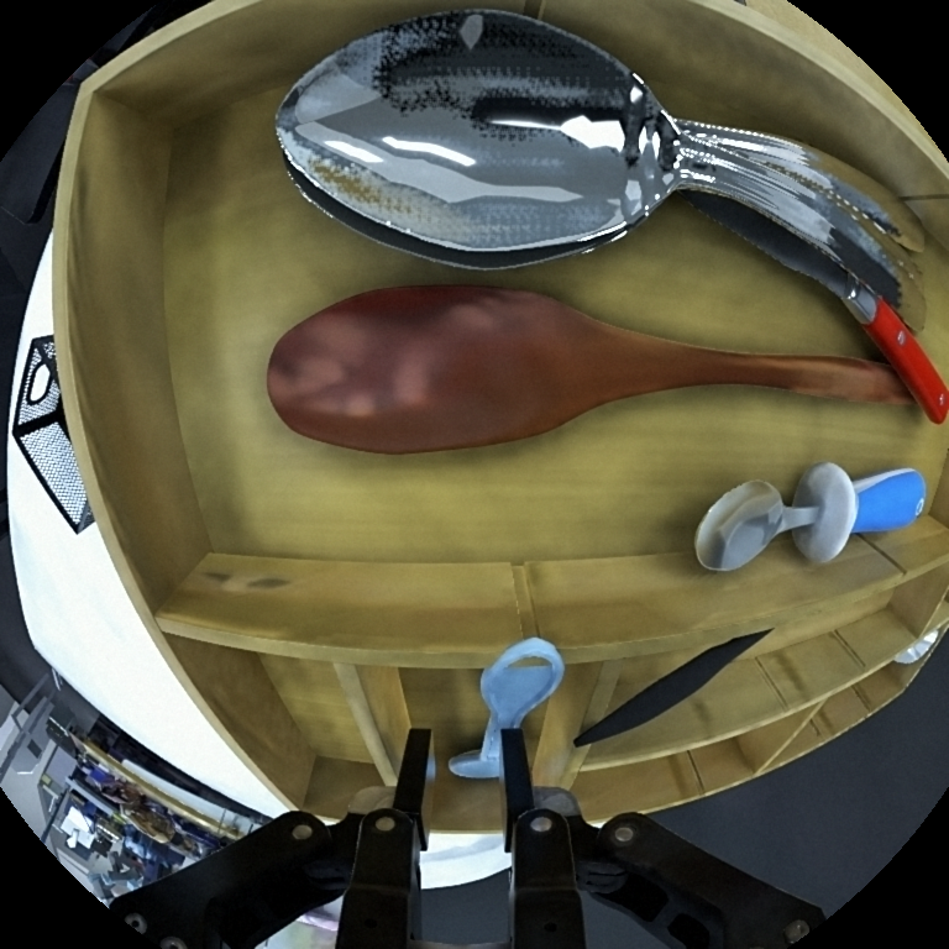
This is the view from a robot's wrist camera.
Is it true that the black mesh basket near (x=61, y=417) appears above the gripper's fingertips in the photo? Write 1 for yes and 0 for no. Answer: 1
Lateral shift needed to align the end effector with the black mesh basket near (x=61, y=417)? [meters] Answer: 0.360 meters to the left
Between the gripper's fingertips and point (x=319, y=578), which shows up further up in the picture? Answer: point (x=319, y=578)
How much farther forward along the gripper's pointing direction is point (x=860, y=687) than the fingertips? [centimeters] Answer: 4.8 centimeters
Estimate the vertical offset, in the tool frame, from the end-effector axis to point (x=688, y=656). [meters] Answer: 0.013 meters up
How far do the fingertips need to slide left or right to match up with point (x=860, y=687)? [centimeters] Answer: 29.2 centimeters to the right
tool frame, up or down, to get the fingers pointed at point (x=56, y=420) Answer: up
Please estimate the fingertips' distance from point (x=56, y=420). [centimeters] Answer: 39.4 centimeters
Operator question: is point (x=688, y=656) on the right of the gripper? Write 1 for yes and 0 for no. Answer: 1
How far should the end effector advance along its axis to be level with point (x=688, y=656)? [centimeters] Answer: 2.8 centimeters
